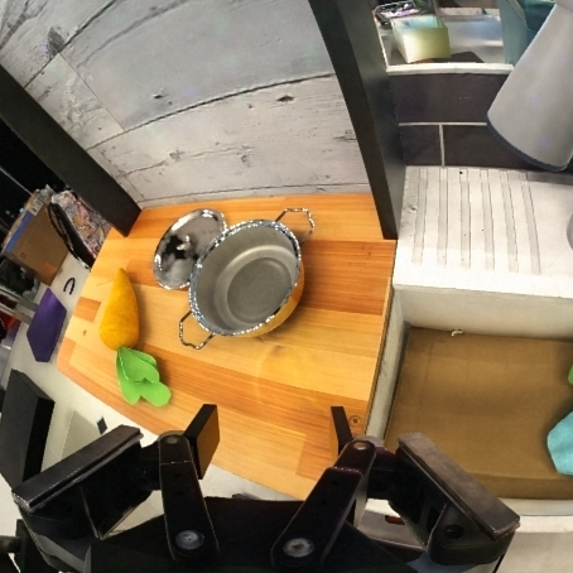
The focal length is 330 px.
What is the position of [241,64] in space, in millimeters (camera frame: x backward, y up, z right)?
(-183, 149, -32)

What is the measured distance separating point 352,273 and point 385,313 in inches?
1.65

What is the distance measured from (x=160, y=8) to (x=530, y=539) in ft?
3.286

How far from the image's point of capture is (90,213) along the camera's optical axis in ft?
4.110

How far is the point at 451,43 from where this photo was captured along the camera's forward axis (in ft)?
3.953

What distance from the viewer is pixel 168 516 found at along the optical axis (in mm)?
65

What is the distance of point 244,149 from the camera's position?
264 mm

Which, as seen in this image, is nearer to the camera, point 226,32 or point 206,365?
point 226,32

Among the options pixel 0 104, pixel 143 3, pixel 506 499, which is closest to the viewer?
pixel 143 3

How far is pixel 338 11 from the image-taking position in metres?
0.102

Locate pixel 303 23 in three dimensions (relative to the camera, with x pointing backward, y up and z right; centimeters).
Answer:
(-14.3, 15.0, 0.8)

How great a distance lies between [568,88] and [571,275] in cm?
16.7

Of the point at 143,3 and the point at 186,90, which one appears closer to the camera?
the point at 143,3

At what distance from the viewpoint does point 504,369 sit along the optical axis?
0.244 m

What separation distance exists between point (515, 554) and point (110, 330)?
87.4 centimetres

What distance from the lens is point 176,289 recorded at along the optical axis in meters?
0.313

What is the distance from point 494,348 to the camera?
260mm
